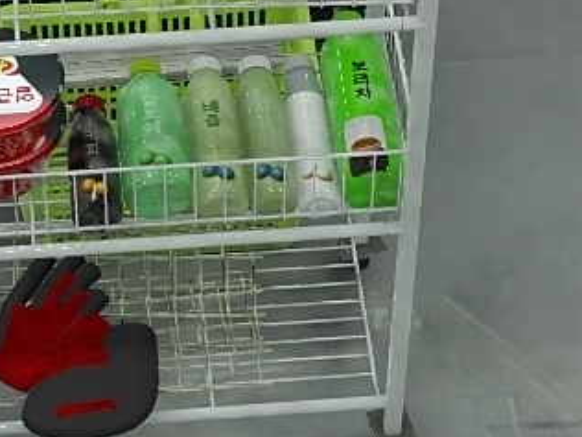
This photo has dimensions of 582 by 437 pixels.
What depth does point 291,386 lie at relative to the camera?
2.792 metres

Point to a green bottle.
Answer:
(144,111)

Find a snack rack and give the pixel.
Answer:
[393, 421]

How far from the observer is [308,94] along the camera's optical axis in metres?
2.491

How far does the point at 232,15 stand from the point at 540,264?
1.436ft

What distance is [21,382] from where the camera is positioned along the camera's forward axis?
2.609 metres

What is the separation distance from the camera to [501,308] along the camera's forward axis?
2867 millimetres

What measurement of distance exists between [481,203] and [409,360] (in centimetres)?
23.5

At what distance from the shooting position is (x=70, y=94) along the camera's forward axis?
9.738 ft

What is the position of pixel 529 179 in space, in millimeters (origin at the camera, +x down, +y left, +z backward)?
(-43, -265, -2988)

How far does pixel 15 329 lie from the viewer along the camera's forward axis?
8.655 feet

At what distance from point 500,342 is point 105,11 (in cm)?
80.2

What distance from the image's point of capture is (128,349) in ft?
8.622

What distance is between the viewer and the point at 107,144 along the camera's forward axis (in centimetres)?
244.0

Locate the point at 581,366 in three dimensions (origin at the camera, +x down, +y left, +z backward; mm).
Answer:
(153, -302, -2820)

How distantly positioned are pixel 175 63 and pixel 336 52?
0.528 ft
